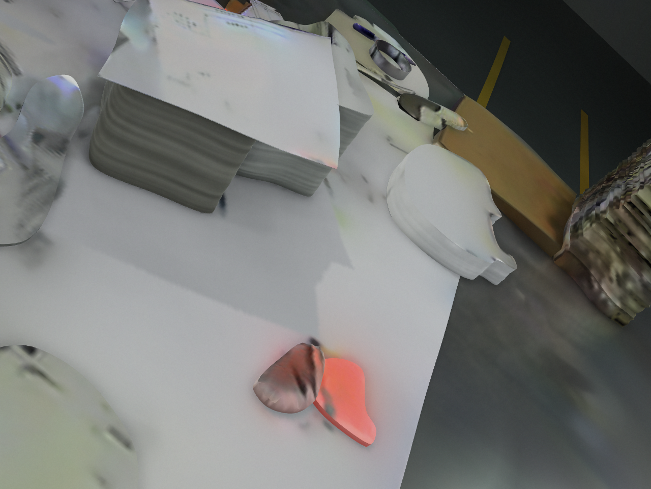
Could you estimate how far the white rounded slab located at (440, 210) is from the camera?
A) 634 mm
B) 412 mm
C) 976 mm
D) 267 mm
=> C)
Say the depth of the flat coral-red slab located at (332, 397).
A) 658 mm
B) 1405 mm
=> A)
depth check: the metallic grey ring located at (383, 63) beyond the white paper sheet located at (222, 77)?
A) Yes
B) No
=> A)
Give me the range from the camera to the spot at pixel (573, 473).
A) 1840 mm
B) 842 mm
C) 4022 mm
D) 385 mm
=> B)
